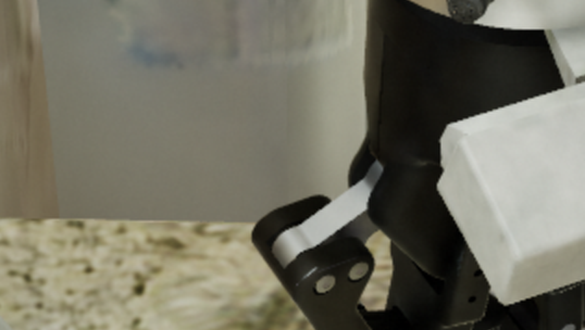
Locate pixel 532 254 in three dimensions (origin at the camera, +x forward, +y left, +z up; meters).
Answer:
(0.720, -0.054, -0.020)

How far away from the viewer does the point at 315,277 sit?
827 millimetres

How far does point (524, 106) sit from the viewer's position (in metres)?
0.75

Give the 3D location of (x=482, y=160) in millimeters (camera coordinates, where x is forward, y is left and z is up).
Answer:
(727, -43, 1)

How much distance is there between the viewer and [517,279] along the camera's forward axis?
2.378ft

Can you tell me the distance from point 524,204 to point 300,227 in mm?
124

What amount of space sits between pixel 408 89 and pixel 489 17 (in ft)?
0.15

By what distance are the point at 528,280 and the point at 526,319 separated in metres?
0.17

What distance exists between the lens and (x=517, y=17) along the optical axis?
76.5 centimetres

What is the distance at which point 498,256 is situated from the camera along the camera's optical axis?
72.7 centimetres

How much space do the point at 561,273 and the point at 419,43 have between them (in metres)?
0.09

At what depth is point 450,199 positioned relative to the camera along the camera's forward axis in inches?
29.22

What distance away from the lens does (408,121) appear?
2.657 ft

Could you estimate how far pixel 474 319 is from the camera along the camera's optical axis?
86.1cm

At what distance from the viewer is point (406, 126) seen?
0.81 meters

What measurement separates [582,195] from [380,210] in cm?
11.0

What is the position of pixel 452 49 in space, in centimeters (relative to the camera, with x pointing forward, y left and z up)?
(78.5, -3.9, 2.8)
